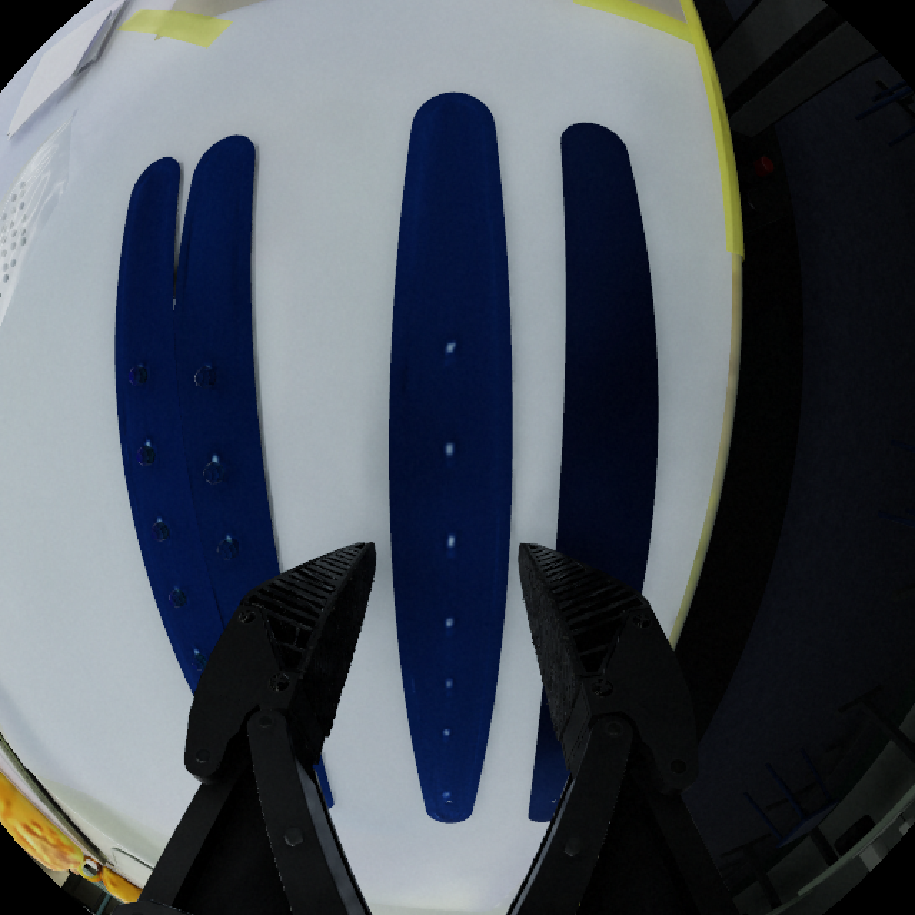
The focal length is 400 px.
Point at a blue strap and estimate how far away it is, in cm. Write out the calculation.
Position in the image: (449, 299)
Edges: (388, 457), (513, 457)
Apparent size = 513 - 388 = 125 px
Real size ≈ 4.6 cm
Depth = focal length × real size / apparent size = 400 × 4.6 / 125 = 14.7 cm
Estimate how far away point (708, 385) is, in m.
0.142
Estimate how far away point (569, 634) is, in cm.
8.6
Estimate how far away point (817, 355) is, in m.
0.853
